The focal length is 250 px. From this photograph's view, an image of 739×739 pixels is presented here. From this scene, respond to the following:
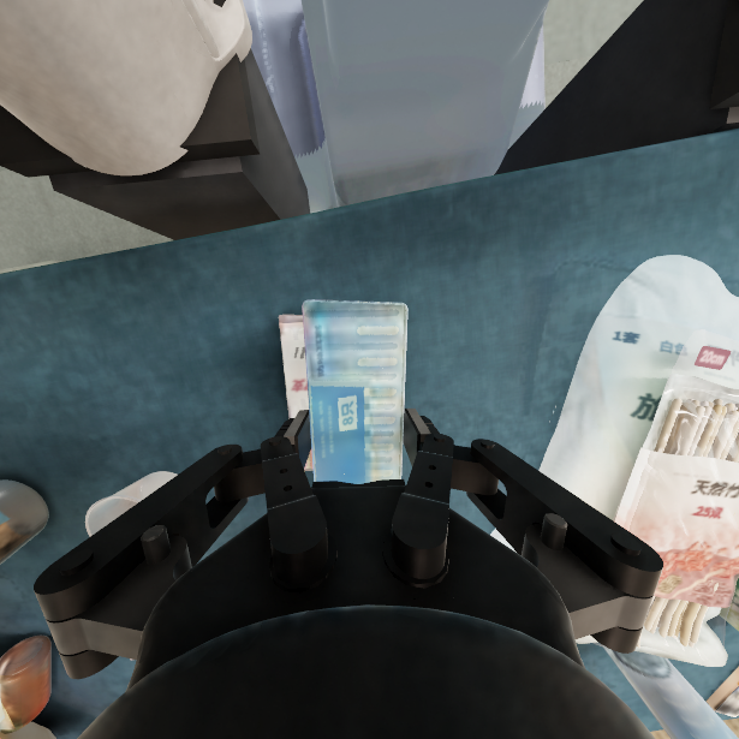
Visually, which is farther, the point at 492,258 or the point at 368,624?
the point at 492,258

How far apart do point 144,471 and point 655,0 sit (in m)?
0.623

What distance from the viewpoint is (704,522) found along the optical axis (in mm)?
201

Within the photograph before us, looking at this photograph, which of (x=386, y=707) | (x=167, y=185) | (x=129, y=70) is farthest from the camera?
(x=167, y=185)

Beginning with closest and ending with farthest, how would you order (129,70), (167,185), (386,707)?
(386,707) → (129,70) → (167,185)

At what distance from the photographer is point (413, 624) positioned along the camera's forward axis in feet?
0.076

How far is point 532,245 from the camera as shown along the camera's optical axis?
20.6 centimetres

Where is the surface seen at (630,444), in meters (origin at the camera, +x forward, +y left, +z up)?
(0.210, -0.213, -0.062)

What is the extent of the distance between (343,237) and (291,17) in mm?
578

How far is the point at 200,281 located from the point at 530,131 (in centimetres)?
51.1

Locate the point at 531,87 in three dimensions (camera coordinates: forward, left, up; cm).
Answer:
(47.0, -28.9, 50.5)

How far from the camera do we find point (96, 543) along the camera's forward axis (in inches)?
2.27

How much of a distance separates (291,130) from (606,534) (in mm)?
677

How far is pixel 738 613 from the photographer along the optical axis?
27.9 cm

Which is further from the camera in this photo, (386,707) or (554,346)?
(554,346)

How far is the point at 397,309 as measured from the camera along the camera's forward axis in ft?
0.427

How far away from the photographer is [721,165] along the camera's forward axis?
201 mm

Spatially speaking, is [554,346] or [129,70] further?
[554,346]

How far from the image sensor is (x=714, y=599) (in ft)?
0.696

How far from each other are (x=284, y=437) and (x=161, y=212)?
10.47 inches

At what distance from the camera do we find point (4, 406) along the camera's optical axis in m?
0.211

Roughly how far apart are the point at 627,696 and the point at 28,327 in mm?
782

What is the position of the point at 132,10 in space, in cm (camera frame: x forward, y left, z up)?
(11.8, 11.0, 16.6)
